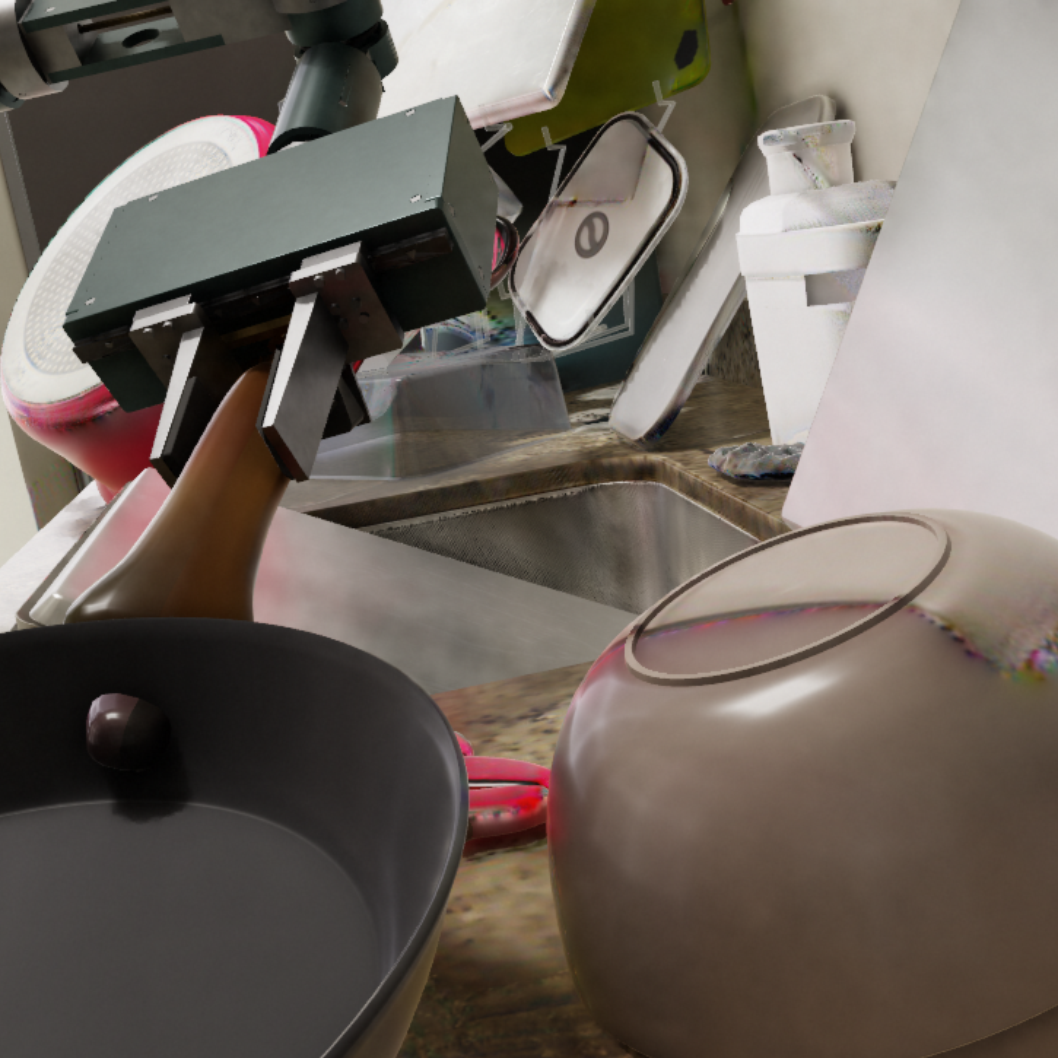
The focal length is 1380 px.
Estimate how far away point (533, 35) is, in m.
0.990
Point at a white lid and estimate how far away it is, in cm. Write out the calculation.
Position in the image: (582, 272)
Opposite edges: (530, 326), (663, 136)
Size in pixels = √((663 - 530)² + (326 - 136)²) = 232 px
Physical size ≈ 17.6 cm
Distance from the camera = focal length · physical size / size in pixels = 1380 · 17.6 / 232 = 104.7 cm
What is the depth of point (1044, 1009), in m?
0.226
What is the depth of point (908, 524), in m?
0.288
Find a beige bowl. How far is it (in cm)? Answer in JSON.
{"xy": [883, 874], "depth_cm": 22.6}
